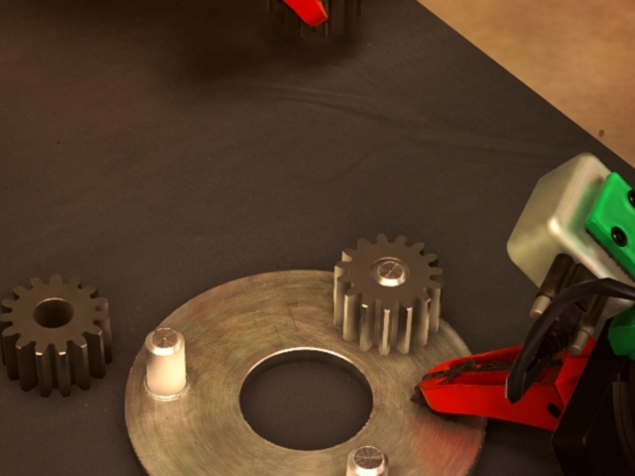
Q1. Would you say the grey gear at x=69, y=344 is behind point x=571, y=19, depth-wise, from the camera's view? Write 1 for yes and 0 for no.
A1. 0

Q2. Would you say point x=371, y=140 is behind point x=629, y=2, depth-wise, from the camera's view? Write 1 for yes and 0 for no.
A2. 0

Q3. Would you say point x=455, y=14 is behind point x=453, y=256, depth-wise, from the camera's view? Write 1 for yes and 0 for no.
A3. 1

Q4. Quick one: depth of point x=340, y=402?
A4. 732 millimeters

